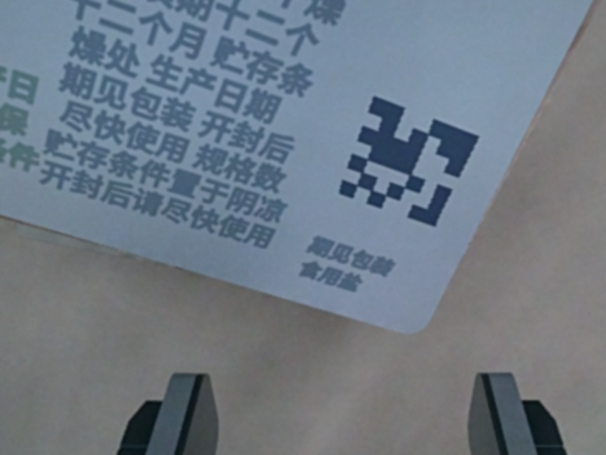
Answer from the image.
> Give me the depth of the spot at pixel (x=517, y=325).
7.4 in
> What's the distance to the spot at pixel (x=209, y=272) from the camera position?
3.0 in
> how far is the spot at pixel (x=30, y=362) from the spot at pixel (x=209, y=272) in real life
6.1 in
